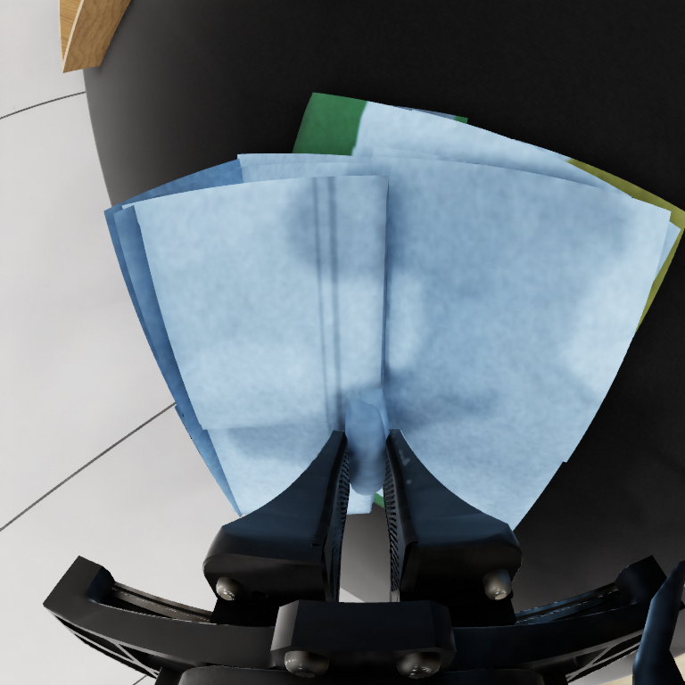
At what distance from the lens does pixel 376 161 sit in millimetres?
83

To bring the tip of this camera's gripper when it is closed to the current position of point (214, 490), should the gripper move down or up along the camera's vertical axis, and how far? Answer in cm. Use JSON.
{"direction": "down", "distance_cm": 18.4}

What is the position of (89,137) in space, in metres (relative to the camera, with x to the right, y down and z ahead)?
(-0.280, -0.227, 0.249)

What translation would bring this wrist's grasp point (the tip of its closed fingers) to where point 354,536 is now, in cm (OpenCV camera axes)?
(0.3, 14.6, 16.5)

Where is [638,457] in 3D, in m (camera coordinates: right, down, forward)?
(0.108, 0.042, 0.085)

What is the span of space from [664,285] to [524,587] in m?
0.212

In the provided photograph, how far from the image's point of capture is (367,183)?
79 millimetres

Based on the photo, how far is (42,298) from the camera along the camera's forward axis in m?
0.249

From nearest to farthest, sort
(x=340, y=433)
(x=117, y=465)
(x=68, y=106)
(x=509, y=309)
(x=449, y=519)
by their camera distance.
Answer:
(x=449, y=519) → (x=509, y=309) → (x=340, y=433) → (x=68, y=106) → (x=117, y=465)

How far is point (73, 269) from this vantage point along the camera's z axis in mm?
272

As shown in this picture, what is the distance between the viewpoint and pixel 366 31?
0.075 metres

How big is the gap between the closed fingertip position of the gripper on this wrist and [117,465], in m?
0.376

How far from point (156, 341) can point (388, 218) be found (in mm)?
76

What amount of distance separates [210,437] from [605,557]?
0.663 ft

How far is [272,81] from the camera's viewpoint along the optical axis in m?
0.105

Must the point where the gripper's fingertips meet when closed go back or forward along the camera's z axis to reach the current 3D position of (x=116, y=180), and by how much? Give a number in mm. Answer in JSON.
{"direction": "forward", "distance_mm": 131}

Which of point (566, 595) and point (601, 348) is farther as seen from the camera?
point (566, 595)

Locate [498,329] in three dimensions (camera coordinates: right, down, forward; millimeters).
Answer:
(42, -4, 85)

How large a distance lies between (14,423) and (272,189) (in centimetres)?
39.0

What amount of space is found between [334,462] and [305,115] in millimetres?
113

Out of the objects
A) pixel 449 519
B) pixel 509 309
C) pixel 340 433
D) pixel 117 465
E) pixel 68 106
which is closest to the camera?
pixel 449 519

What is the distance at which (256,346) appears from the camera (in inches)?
3.89

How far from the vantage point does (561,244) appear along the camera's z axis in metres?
0.064

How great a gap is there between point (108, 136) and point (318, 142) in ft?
0.927

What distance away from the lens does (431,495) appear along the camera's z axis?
0.236 ft

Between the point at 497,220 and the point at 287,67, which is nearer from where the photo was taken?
the point at 497,220

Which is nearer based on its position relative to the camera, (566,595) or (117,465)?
(566,595)
